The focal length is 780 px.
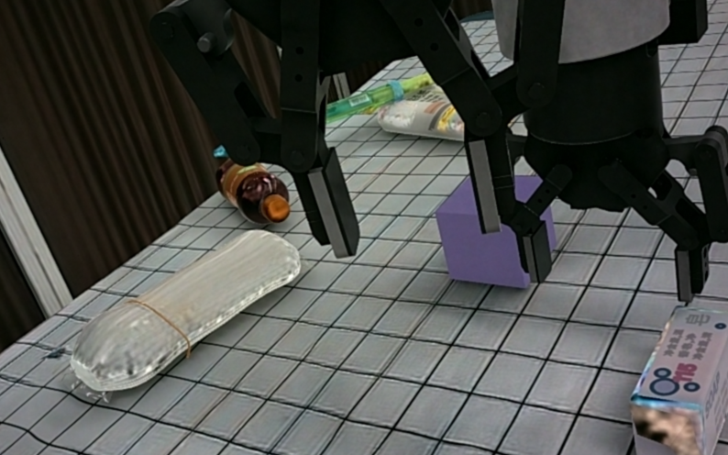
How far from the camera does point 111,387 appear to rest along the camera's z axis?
0.62 metres

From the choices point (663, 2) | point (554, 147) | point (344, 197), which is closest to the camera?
point (344, 197)

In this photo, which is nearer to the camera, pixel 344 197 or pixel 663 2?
pixel 344 197

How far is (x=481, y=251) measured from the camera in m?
0.63

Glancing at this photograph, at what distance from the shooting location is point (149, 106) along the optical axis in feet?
3.12

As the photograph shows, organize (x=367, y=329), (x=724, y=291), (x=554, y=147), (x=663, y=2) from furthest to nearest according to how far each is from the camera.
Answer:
(x=367, y=329) → (x=724, y=291) → (x=554, y=147) → (x=663, y=2)

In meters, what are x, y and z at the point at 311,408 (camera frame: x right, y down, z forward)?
(-0.038, 0.131, 0.565)

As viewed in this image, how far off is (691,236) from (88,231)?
26.43 inches

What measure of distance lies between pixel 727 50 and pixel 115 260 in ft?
2.60

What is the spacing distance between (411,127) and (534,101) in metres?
0.72

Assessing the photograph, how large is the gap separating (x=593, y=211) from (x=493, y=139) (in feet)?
1.58

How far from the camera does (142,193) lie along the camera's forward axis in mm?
950

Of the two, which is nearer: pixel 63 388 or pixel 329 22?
pixel 329 22

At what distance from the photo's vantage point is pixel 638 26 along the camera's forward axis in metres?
0.38

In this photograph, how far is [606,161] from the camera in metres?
0.44

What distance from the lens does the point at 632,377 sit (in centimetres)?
51.4

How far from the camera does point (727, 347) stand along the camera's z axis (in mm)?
453

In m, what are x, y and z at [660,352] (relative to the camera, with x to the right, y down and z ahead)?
(0.170, 0.072, 0.454)

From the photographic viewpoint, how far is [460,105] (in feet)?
0.83

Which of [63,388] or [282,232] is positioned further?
[282,232]

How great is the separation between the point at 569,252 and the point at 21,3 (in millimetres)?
608

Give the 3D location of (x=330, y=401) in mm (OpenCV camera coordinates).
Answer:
(-24, 126, 567)

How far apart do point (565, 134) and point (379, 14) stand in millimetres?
204
